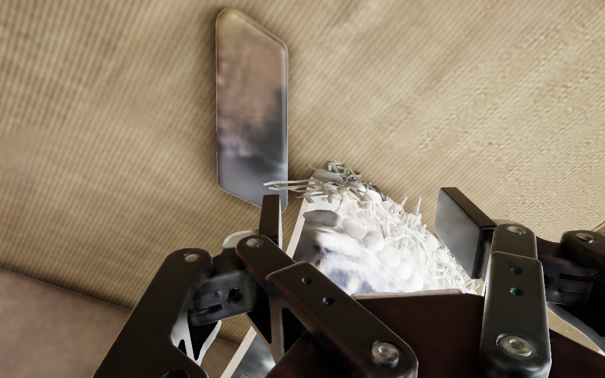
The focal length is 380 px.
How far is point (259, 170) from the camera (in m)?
0.264
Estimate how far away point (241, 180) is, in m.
0.268
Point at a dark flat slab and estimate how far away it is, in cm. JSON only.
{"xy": [262, 74], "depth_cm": 22.8}
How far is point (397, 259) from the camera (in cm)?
25.4
